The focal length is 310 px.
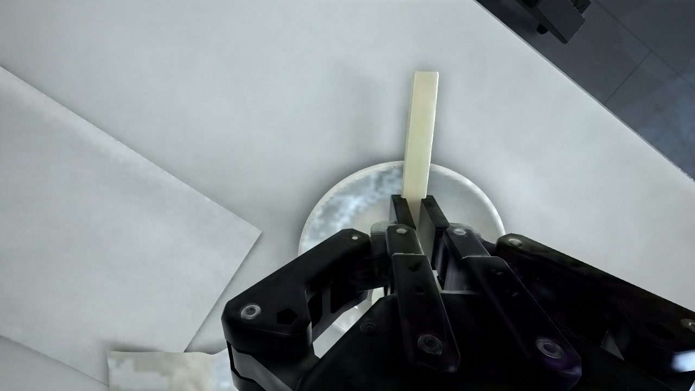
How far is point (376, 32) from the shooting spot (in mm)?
161

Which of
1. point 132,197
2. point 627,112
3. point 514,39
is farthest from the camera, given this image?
point 627,112

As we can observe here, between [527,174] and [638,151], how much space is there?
2.42 inches

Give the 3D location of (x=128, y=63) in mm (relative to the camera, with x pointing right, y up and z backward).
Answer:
(-118, 71, -167)

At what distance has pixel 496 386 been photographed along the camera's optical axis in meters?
0.066

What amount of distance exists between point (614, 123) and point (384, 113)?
127mm

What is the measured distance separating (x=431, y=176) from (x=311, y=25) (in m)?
0.100

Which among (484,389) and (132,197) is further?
(132,197)

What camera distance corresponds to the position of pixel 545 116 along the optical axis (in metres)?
0.171

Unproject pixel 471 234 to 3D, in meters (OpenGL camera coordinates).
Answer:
(0.048, -0.015, -0.119)

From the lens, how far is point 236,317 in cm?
7.9

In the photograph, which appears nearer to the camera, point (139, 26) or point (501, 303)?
point (501, 303)

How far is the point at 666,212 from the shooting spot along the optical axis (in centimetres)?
18.6

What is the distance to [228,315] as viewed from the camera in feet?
0.262

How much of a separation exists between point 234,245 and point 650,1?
1317 mm

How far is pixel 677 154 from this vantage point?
1.023m

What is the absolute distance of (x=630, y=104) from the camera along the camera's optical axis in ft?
3.216
